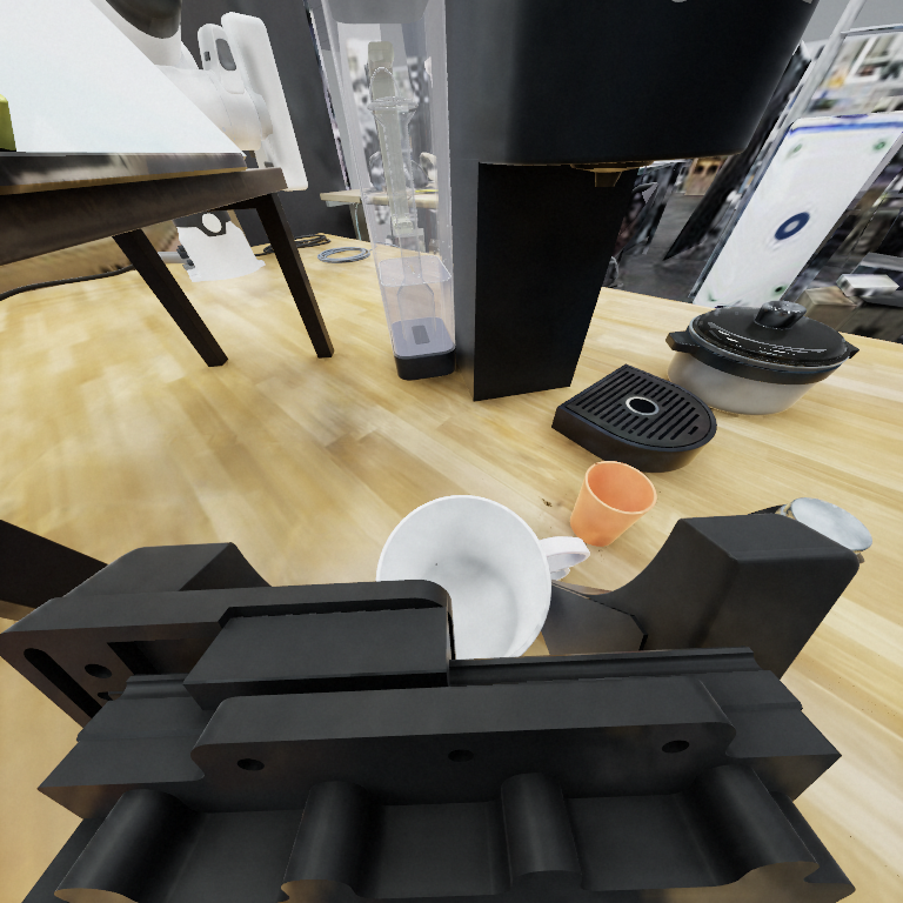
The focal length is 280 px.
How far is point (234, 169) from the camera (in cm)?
20.5
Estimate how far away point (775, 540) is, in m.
0.04
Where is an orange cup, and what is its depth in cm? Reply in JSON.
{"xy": [620, 503], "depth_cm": 20.4}
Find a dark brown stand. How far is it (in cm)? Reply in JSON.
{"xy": [25, 179], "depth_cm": 9.4}
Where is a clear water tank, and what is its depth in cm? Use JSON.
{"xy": [417, 285], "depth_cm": 28.4}
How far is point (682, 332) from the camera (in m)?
0.31
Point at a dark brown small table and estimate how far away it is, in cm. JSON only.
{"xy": [89, 219], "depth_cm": 12.0}
